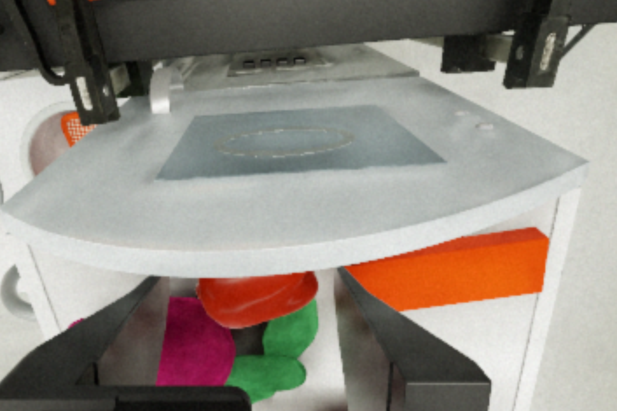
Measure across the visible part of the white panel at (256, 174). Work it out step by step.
Physical size: about 23.8 cm
Endpoints: (47, 166), (571, 188)
Apparent size = sqrt((571 - 47)^2 + (188 - 166)^2) = 524 px
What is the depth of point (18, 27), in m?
0.27
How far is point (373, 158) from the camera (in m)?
0.21
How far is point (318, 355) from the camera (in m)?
0.23
